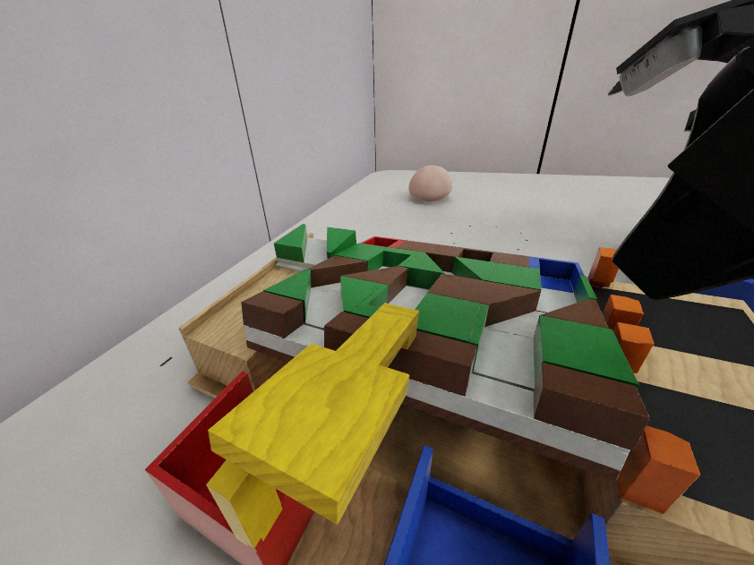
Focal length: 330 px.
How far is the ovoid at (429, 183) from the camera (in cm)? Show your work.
True span ≈ 6.6 cm
Endpoints: (409, 183), (452, 183)
Apparent span = 452 - 409 = 43 px
Depth = focal length · true span / apparent span = 330 · 6.6 / 43 = 50.7 cm
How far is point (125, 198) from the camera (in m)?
0.299
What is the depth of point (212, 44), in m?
0.348
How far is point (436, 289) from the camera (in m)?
0.200
